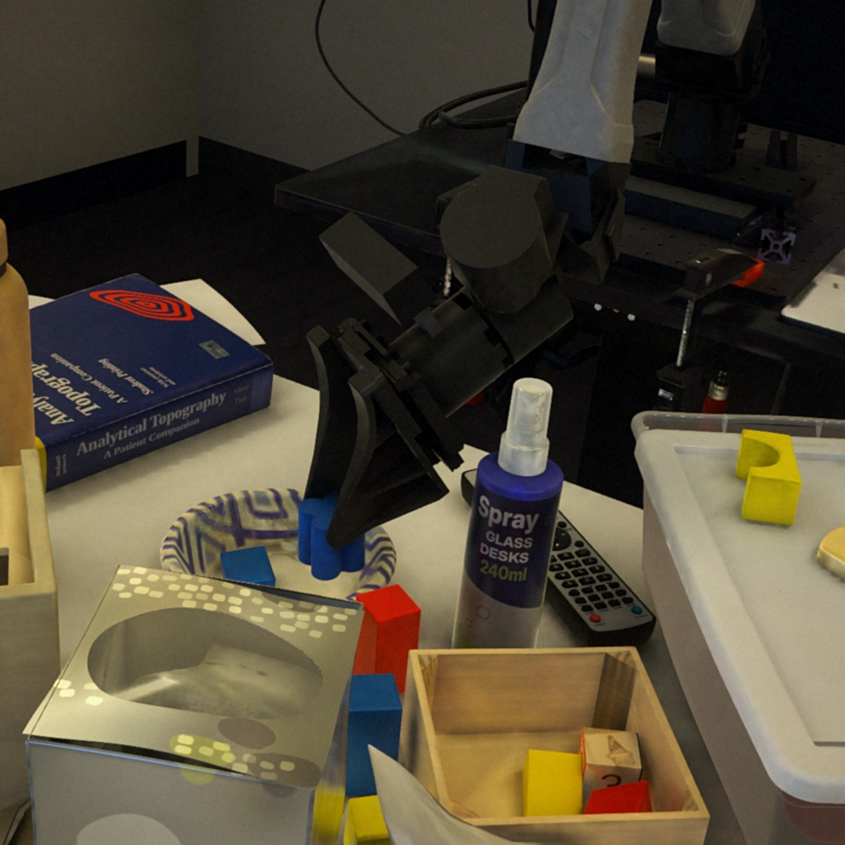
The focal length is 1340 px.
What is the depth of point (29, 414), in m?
0.828
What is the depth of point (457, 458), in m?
0.819
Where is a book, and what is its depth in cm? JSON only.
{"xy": [166, 375], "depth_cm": 104.1}
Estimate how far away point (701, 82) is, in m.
1.121
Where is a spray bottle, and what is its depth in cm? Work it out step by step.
Position in the image: (493, 578)
Opposite edges: (466, 538), (551, 550)
Span in pixels = √((551 - 466)² + (550 - 538)²) = 86 px
Physical span ≈ 5.1 cm
Depth = focal length × physical span / span in pixels = 1340 × 5.1 / 86 = 79.5 cm
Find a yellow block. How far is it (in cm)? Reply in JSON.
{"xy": [757, 451], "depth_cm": 82.9}
